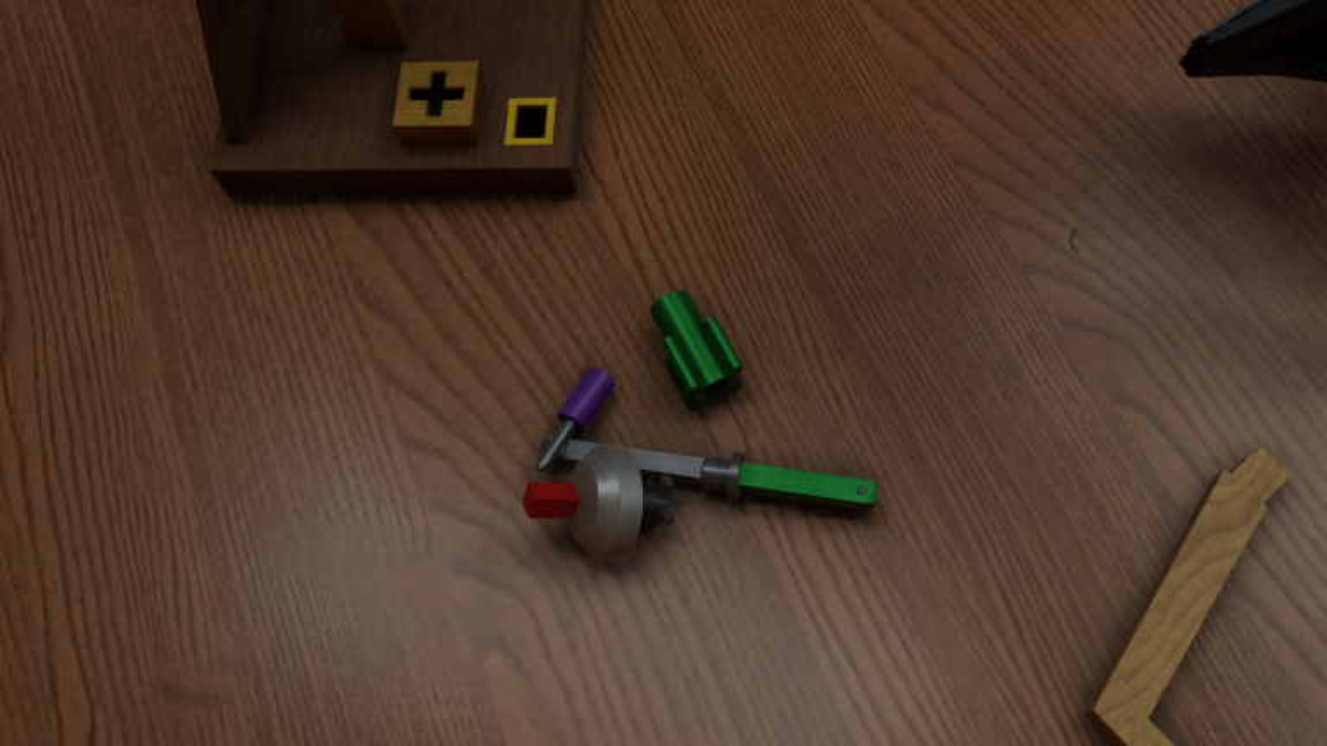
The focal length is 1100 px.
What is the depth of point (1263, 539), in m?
0.439
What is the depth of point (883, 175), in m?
0.516
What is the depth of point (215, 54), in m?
0.472
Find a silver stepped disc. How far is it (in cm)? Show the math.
Position in the image: (605, 531)
Edges: (579, 461), (628, 552)
Size in pixels = √((628 - 579)² + (552 - 461)²) = 103 px
Physical size ≈ 4.0 cm
Depth = focal length · physical size / size in pixels = 1100 · 4.0 / 103 = 42.7 cm
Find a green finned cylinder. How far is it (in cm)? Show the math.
Position in the image: (705, 361)
Edges: (666, 295), (720, 395)
Size in pixels = √((720 - 666)² + (395 - 295)²) = 114 px
Physical size ≈ 4.8 cm
Depth = focal length · physical size / size in pixels = 1100 · 4.8 / 114 = 46.3 cm
